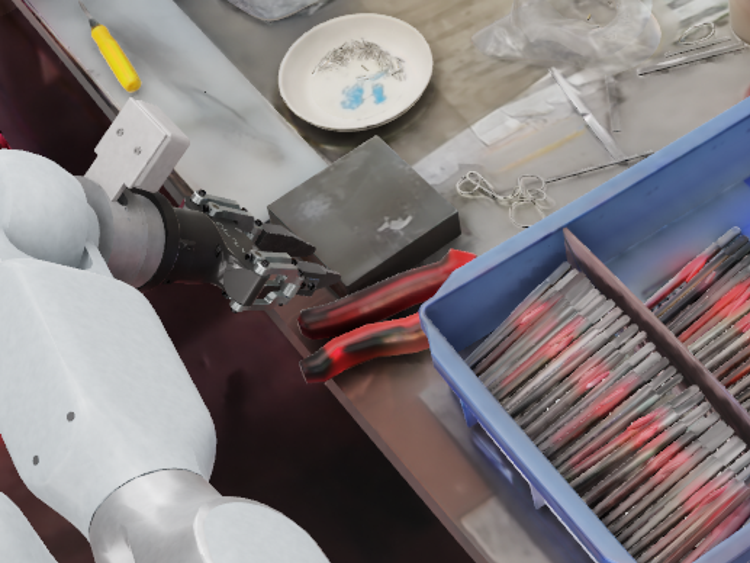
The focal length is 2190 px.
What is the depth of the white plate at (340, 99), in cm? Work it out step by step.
Physical size ≈ 12.2 cm
Opposite edges: (278, 72), (431, 72)
Size in the image = 431 - 278 = 153 px
Distance from the camera = focal length · physical size / size in the image = 2190 · 12.2 / 153 = 174.6 cm
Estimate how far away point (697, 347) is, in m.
1.521
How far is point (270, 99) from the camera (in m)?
1.737
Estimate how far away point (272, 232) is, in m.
1.533
